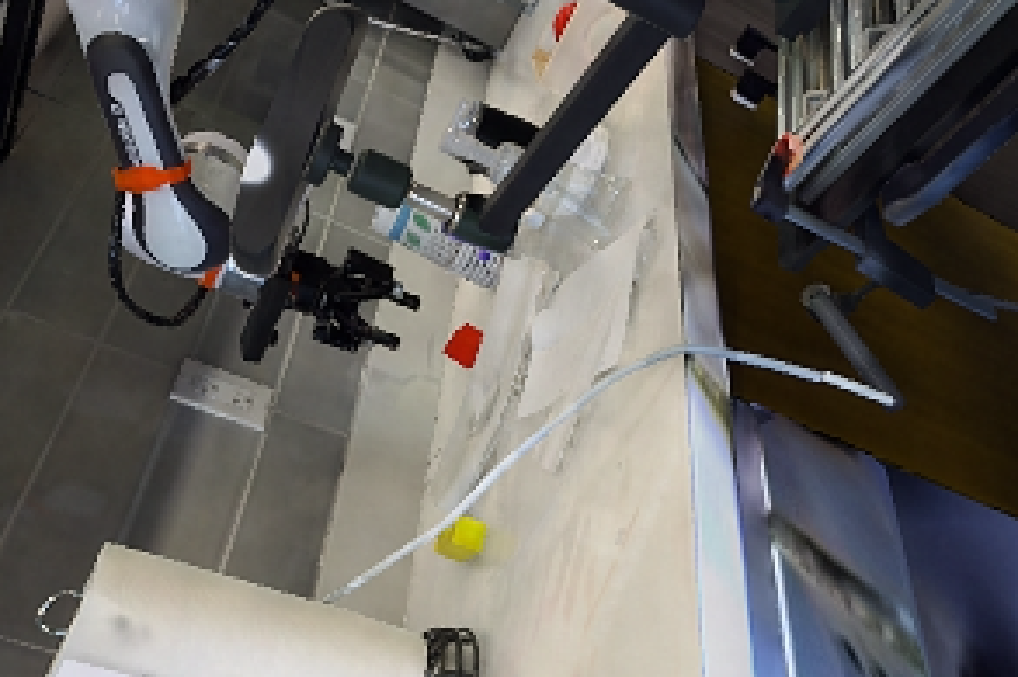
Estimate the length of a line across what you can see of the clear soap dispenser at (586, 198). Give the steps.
True span ≈ 6.5 cm
Opposite edges: (566, 228), (604, 174)
Span in pixels = √((604 - 566)² + (228 - 174)²) = 66 px
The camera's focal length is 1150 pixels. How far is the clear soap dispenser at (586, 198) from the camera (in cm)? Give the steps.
Depth = focal length · true span / span in pixels = 1150 · 6.5 / 66 = 113.3 cm
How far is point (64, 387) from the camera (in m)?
1.30
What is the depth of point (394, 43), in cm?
213.9
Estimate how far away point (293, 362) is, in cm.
150.2
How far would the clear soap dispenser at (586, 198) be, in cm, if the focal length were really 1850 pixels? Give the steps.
Depth = focal length · true span / span in pixels = 1850 · 6.5 / 66 = 182.2 cm
